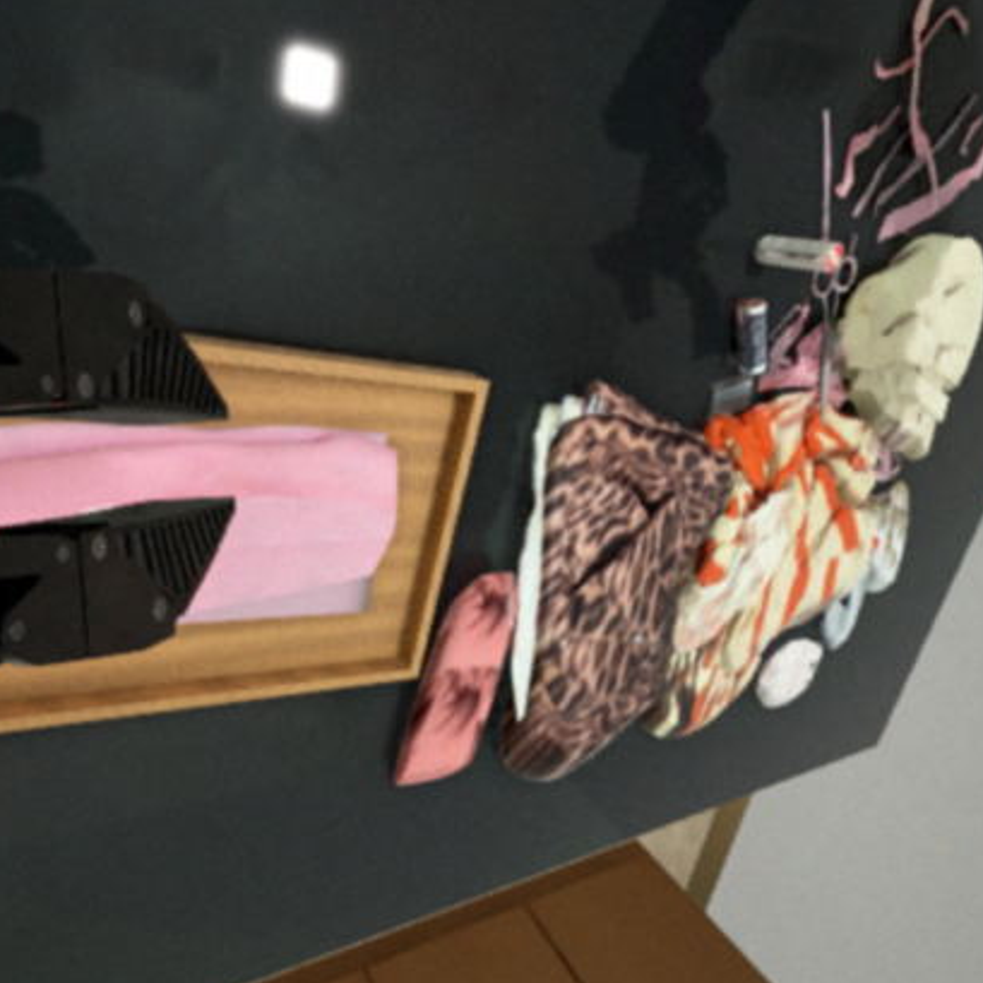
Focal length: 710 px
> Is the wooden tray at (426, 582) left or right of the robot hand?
Right
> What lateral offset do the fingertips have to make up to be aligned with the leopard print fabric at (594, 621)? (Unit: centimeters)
Right 16.5 cm
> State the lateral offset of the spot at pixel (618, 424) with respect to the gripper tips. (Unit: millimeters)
Right 175 mm
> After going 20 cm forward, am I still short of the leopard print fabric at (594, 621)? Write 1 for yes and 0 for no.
1
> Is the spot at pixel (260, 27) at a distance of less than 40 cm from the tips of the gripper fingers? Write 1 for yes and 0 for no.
1
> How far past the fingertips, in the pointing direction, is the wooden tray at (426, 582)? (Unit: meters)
0.287 m
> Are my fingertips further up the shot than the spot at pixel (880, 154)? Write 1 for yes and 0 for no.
0
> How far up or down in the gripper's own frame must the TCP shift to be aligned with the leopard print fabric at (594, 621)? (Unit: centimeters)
Down 13.4 cm
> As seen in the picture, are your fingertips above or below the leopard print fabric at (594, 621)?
Above
